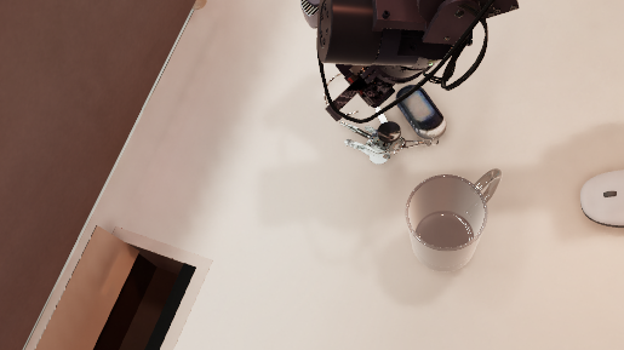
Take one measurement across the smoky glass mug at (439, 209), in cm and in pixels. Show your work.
Actual size ~ 7.5 cm
Endpoints: (408, 199), (485, 225)
Size in the image = sqrt((485 - 408)**2 + (225 - 199)**2) = 81 px
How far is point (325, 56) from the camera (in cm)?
56.2
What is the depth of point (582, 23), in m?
0.808
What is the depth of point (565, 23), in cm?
81.0
